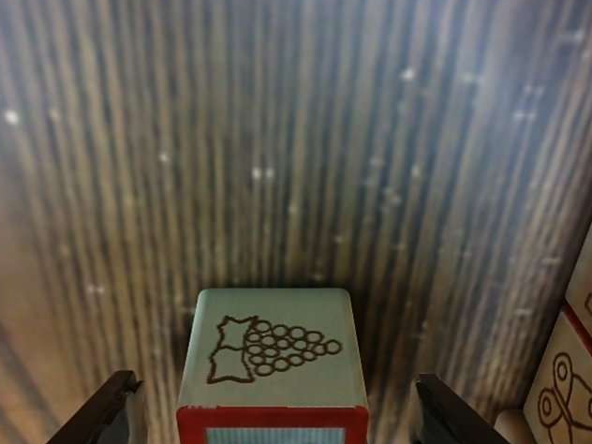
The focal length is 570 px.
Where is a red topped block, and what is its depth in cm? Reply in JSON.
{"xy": [259, 419], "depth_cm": 8.6}
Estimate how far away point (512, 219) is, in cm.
10.3
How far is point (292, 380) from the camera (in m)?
0.090
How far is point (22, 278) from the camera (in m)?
0.110
